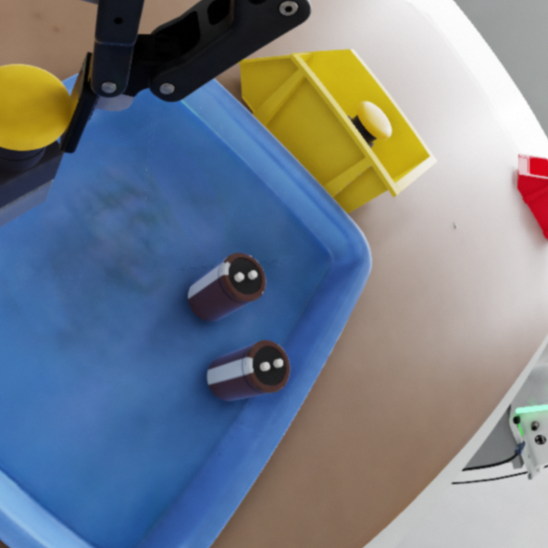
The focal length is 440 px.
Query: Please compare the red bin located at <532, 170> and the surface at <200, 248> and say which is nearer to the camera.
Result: surface at <200, 248>
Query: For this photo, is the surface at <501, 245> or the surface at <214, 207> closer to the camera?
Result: surface at <214, 207>
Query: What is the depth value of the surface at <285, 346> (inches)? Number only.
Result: 12.0
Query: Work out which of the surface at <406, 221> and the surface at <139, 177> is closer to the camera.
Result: surface at <139, 177>
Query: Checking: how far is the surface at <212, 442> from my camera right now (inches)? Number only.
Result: 9.8
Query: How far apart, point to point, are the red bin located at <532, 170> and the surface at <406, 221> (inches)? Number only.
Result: 23.3
